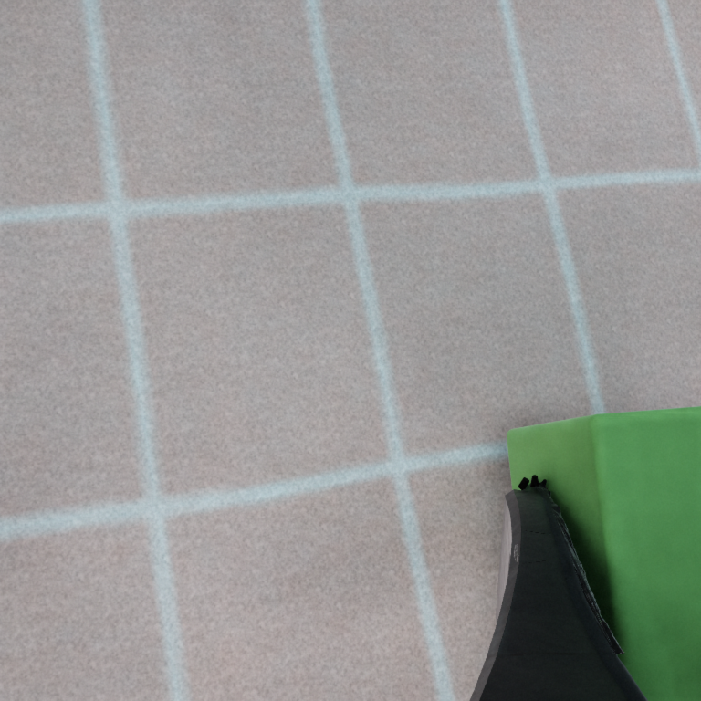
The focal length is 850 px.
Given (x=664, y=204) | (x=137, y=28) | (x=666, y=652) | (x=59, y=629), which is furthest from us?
(x=664, y=204)

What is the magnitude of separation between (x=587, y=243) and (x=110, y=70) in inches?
3.58

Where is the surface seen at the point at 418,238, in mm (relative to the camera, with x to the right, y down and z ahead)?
(12, -20, 150)

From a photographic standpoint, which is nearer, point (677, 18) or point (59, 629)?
point (59, 629)

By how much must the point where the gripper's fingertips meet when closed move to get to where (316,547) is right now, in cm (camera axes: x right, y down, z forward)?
(-5.0, 0.5, 1.6)

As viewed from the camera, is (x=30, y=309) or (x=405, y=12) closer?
(x=30, y=309)

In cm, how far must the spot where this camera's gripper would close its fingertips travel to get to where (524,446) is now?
2.4

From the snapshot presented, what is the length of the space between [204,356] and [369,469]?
0.032 metres

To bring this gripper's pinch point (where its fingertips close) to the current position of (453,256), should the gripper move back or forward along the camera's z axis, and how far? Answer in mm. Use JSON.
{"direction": "forward", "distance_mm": 34}

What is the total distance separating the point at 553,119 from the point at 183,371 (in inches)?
3.44

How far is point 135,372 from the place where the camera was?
131 mm

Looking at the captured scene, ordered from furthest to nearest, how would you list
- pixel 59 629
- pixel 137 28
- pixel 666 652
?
1. pixel 137 28
2. pixel 59 629
3. pixel 666 652

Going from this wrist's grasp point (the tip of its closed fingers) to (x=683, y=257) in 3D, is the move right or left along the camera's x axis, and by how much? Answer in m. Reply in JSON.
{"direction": "right", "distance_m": 0.021}

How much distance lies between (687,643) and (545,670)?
0.033 m

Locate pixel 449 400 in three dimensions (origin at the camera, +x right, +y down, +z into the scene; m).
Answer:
(0.017, 0.009, 0.145)

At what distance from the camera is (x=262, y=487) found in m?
0.133

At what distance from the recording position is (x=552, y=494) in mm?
111

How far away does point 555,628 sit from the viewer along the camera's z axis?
77mm

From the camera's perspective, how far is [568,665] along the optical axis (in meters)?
0.071

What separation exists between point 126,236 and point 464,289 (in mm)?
59

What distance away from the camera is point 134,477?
128 mm

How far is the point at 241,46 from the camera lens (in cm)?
14.9

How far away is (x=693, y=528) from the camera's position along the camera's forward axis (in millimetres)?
97

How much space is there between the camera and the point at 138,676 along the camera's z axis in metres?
0.121

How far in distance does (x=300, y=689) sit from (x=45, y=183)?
0.288ft

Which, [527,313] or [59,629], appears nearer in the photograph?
[59,629]

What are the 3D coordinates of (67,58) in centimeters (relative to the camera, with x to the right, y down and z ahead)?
(-4.7, -4.8, 14.0)
